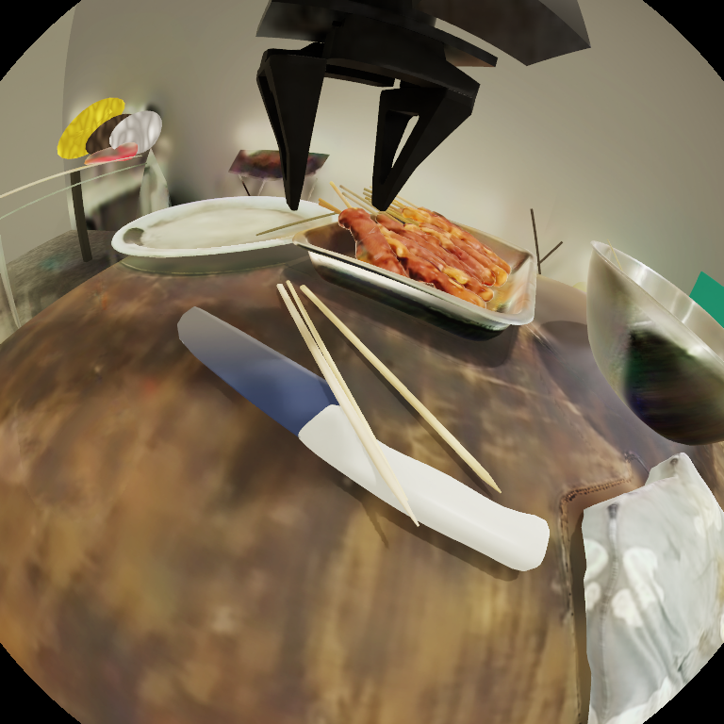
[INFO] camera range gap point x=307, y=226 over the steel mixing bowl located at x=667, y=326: 26.3 cm
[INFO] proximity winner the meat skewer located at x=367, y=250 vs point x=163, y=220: the meat skewer located at x=367, y=250
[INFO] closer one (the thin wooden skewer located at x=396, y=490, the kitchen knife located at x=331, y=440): the thin wooden skewer
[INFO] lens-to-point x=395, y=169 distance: 14.2 cm
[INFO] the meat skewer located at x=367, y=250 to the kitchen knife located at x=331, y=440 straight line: 19.5 cm
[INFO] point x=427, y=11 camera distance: 4.1 cm
